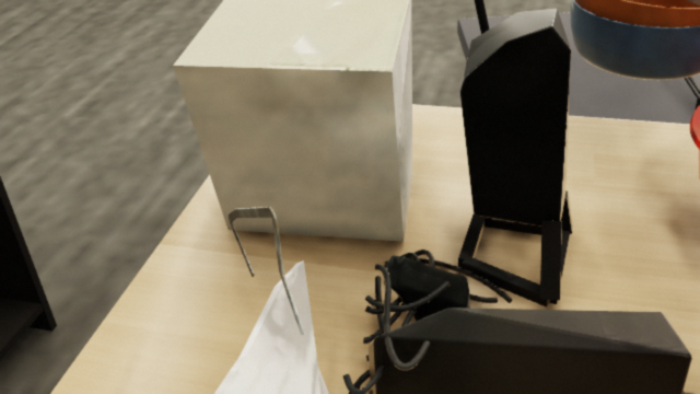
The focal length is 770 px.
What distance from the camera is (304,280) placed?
1.352ft

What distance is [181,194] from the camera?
7.789ft

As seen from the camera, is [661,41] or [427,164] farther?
[427,164]

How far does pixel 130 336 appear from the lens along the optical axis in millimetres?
487

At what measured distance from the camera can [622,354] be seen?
1.239 feet

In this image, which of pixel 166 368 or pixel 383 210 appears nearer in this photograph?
pixel 166 368

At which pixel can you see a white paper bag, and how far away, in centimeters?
(259,367), 35.0 centimeters

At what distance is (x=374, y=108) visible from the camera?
45.7cm

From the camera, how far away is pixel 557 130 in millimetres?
449

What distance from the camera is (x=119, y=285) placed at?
6.677 ft

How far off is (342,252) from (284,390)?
19.8 cm

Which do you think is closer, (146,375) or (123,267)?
(146,375)

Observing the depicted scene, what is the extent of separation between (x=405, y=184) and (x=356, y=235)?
51 mm

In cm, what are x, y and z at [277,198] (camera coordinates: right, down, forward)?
(-5.0, 0.1, 53.5)

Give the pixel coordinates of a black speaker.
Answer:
(518, 153)

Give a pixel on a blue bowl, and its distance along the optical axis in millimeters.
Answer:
(676, 47), 525 millimeters

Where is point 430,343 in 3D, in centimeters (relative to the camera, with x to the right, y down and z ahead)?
(4.1, 7.5, 40.0)

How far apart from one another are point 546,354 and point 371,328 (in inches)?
4.97

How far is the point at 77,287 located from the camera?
2039mm

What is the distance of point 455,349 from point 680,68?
0.917 ft
